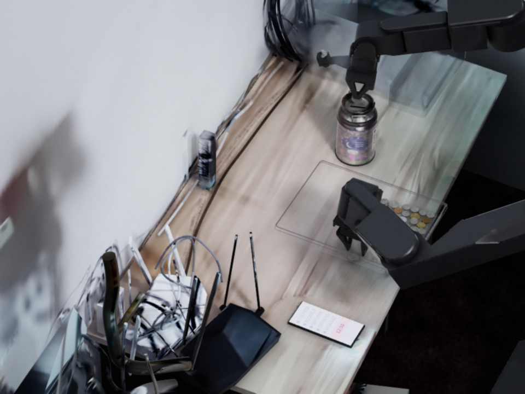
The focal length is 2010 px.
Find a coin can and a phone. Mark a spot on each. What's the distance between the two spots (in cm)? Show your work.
Coin can: at (361, 137), depth ≈ 465.3 cm
Phone: at (304, 313), depth ≈ 436.1 cm
Gap across the image ≈ 41.2 cm
Depth gap = 465.3 − 436.1 = 29.2 cm
Straight-line distance = √(gap across the image² + depth gap²) = √(41.2² + 29.2²) = 50.5 cm
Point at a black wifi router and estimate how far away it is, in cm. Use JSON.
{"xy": [224, 353], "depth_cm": 422.2}
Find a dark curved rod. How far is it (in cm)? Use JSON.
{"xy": [112, 292], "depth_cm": 392.9}
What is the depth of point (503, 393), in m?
4.871
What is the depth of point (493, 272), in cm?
551.9
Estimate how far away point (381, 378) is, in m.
5.223
